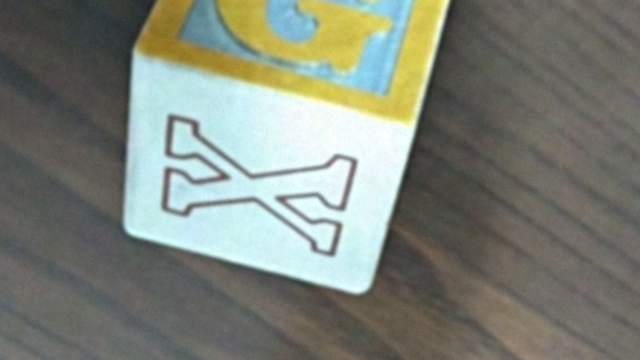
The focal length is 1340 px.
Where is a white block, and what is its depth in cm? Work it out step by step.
Position in the image: (300, 172)
Endpoints: (133, 48), (415, 125)
Size in pixels = √((415 - 133)² + (125 - 48)²) = 292 px
Real size ≈ 2.9 cm
Distance from the camera = focal length · real size / size in pixels = 1340 · 2.9 / 292 = 13.3 cm
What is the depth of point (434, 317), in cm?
20.9
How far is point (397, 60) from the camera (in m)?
0.143
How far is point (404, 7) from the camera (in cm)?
15.0
